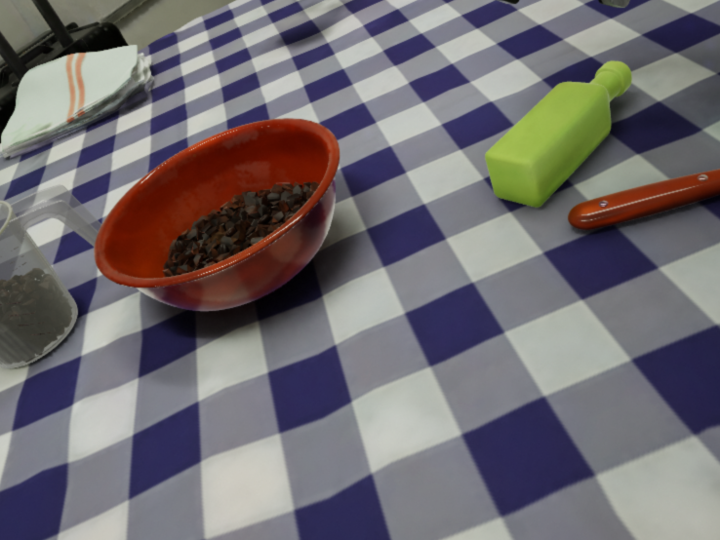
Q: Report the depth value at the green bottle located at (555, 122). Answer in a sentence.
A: In this image, the depth of the green bottle located at (555, 122) is roughly 384 millimetres.
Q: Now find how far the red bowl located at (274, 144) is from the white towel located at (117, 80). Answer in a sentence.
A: The direct distance between the white towel located at (117, 80) and the red bowl located at (274, 144) works out to 388 millimetres.
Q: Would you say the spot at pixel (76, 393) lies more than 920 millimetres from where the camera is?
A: Nope.
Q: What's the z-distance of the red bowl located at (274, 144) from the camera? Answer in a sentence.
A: Seen from the camera, the red bowl located at (274, 144) lies at a depth of 465 millimetres.
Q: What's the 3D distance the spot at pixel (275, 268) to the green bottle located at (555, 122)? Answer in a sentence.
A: The green bottle located at (555, 122) lies at a distance from the spot at pixel (275, 268) of about 181 millimetres.
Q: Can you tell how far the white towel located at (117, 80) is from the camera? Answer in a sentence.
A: Measured from the camera, the white towel located at (117, 80) is 761 millimetres away.
